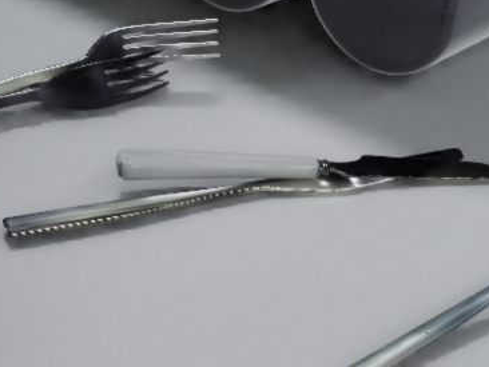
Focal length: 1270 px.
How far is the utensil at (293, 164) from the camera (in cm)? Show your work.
Real span: about 18.4 cm
Edge pixels: (116, 164), (488, 164)
Span in pixels = 488 - 116 = 372 px
Depth = focal length * real span / span in pixels = 1270 * 18.4 / 372 = 62.8 cm
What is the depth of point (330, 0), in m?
0.729
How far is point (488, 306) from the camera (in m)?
0.526
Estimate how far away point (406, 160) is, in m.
0.636
